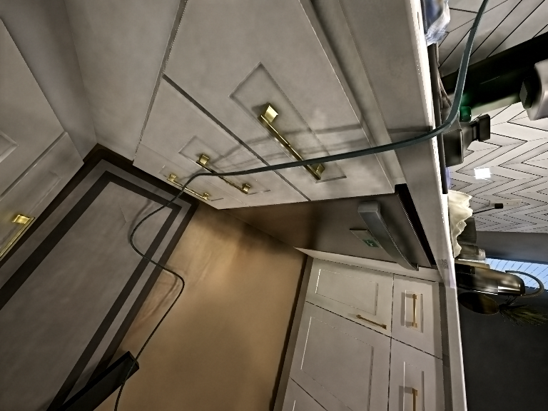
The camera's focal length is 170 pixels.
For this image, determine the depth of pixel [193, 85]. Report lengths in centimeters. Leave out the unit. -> 22.9
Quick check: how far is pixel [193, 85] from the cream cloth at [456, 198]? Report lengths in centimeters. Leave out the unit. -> 77.0
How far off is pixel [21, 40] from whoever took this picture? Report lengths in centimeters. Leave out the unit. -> 18.3
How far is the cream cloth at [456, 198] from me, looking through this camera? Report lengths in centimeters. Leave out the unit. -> 53.6
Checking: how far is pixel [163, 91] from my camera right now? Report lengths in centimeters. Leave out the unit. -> 25.3
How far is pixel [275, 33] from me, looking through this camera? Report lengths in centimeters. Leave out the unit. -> 15.3
